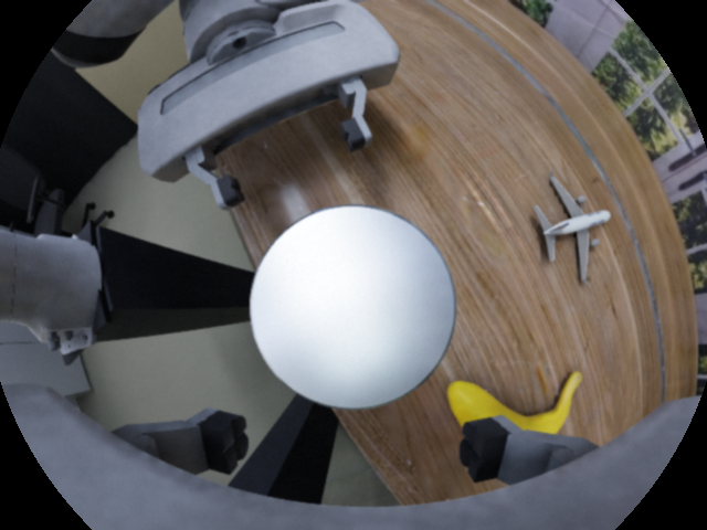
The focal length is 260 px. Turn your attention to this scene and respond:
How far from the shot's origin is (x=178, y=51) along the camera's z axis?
3.045 feet

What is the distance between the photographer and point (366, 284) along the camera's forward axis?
0.095 meters

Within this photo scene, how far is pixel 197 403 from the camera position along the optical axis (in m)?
1.040

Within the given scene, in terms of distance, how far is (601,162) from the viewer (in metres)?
0.235

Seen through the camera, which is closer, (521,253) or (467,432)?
(467,432)

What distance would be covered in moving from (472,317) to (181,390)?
4.826ft

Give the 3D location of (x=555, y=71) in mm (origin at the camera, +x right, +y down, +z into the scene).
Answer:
(362, -348, 262)

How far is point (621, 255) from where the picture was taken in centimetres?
21.6

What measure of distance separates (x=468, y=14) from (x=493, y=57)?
15.7cm

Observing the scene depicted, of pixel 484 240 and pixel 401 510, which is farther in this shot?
pixel 484 240

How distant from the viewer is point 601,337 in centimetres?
20.5

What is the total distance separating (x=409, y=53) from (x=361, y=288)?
355 millimetres

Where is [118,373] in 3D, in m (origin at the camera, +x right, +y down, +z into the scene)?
(-1.539, 0.713, 1.069)

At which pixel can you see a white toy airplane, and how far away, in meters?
(578, 226), 0.202 meters

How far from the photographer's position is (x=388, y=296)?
0.094 m

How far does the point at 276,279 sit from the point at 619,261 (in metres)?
0.411

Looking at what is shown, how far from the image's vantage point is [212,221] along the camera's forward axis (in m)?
1.165

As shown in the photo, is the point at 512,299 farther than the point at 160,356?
No
